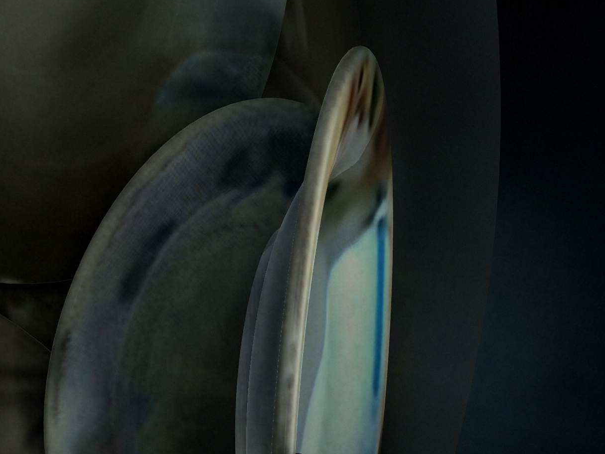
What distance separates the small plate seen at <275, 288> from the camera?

12.0 centimetres

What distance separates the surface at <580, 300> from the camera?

19.5 centimetres

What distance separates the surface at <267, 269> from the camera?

13.0 centimetres

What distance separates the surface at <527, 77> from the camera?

19.5 centimetres

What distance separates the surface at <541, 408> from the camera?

19.9 centimetres

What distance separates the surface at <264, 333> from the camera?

12.0 centimetres

